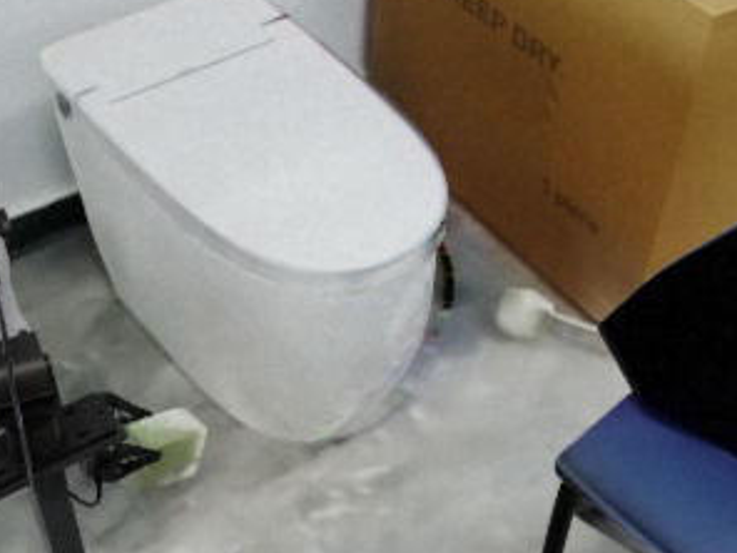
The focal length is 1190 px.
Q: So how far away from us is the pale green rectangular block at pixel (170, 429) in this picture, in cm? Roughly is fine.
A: 178
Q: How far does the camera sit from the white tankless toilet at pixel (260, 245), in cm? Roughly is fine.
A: 162
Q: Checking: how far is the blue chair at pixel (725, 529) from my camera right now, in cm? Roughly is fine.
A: 138
